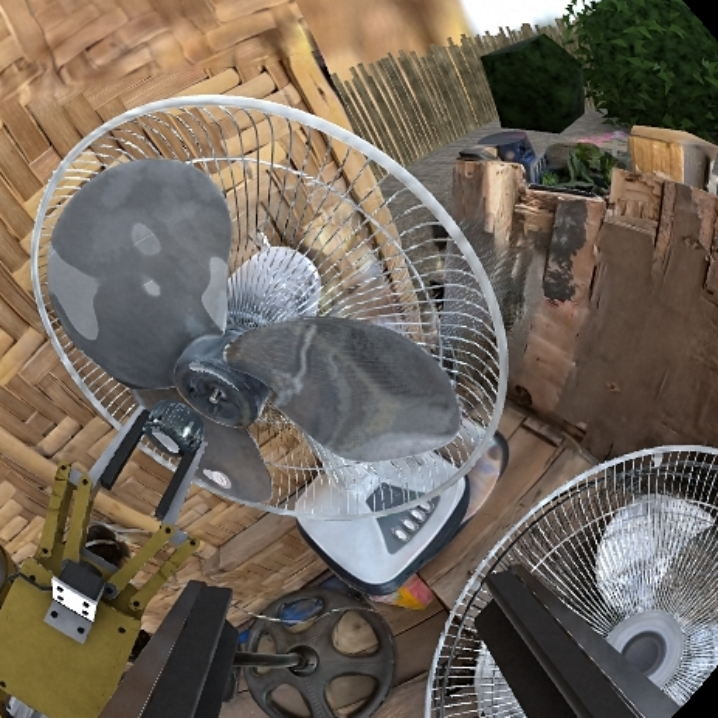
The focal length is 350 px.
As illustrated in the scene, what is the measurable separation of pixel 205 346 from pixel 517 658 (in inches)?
11.51

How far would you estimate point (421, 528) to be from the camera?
49.5 centimetres

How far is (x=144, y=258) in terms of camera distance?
9.03 inches

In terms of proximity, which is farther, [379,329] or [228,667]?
[379,329]

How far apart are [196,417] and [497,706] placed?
464 millimetres

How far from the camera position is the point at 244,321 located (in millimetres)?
307

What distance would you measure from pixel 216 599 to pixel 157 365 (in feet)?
0.924

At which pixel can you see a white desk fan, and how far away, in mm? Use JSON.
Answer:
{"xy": [386, 548], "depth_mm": 482}

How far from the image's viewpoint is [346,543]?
51.0cm

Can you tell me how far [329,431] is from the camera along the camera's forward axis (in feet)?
1.109

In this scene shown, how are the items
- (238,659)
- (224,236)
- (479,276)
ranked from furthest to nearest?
(238,659) > (224,236) > (479,276)

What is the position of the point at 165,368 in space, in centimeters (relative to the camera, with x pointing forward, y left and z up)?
(29.8, 18.3, -0.9)

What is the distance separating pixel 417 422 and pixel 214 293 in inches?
7.53

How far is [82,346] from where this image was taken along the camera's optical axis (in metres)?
0.272

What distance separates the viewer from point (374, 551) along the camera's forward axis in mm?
483

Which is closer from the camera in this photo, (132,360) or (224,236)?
(224,236)

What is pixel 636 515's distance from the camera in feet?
1.113

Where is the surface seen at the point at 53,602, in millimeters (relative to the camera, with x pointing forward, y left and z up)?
(109, 167, -143)

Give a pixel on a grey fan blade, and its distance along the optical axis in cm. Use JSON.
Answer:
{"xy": [162, 233], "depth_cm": 21.7}

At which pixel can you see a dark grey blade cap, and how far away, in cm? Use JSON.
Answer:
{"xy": [185, 428], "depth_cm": 23.0}
